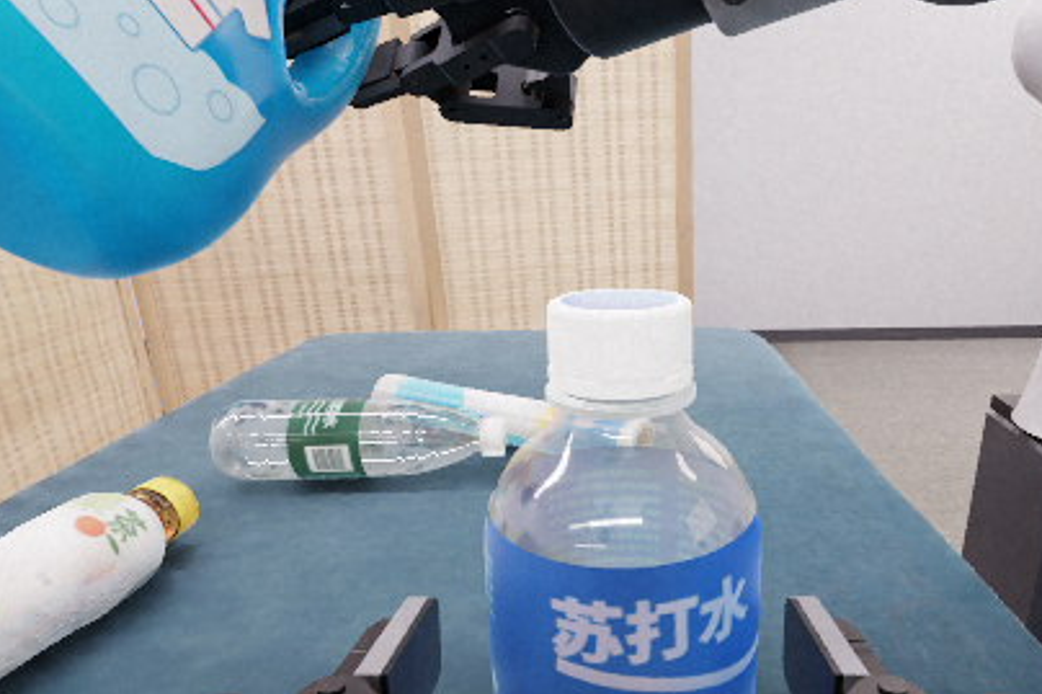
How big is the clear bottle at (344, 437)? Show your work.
Real span ≈ 20.5 cm
Edges: (209, 441), (479, 435)
Span in pixels = √((479 − 209)² + (441 − 435)²) = 270 px
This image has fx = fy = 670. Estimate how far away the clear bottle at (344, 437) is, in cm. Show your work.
Distance from the camera = focal length × real span ÷ span in pixels = 670 × 20.5 ÷ 270 = 50.9 cm
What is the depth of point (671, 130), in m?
1.204
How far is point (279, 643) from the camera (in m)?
0.360
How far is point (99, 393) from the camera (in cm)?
104.6
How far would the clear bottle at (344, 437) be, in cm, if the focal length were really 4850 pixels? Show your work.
Distance from the camera = focal length × real span ÷ span in pixels = 4850 × 20.5 ÷ 270 = 368.2 cm
